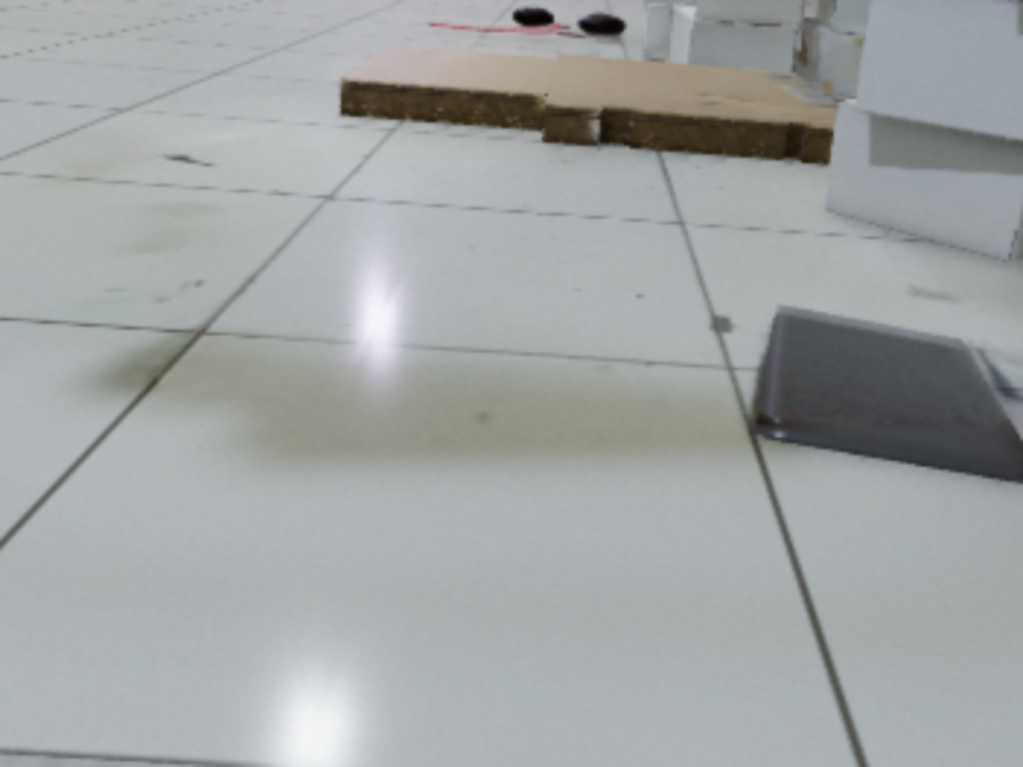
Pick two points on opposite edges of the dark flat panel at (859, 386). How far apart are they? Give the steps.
True span ~ 13.2 cm
Edges: (764, 370), (1005, 412)
Span in the image = sqrt((1005 - 764)**2 + (412 - 370)**2) = 245 px
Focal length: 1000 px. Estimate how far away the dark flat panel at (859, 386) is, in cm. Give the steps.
Distance from the camera = focal length * true span / span in the image = 1000 * 13.2 / 245 = 53.9 cm
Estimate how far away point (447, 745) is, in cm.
30.2
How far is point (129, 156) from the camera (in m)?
0.948
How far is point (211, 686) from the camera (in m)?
0.317
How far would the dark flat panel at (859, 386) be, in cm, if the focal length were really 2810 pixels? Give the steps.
Distance from the camera = focal length * true span / span in the image = 2810 * 13.2 / 245 = 151.4 cm
